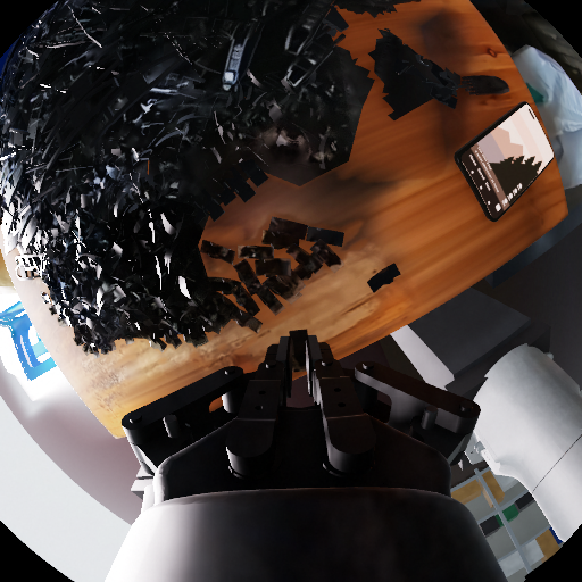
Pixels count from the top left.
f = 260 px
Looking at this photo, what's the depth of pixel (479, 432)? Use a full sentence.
Relative to the camera, pixel (479, 432) sits at a depth of 20.7 centimeters.
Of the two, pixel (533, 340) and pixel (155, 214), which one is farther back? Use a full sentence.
Comparing pixel (533, 340) with pixel (155, 214), the object at greater depth is pixel (533, 340).
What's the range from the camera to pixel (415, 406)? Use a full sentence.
The distance from the camera to pixel (415, 406) comes out to 8.0 centimeters.
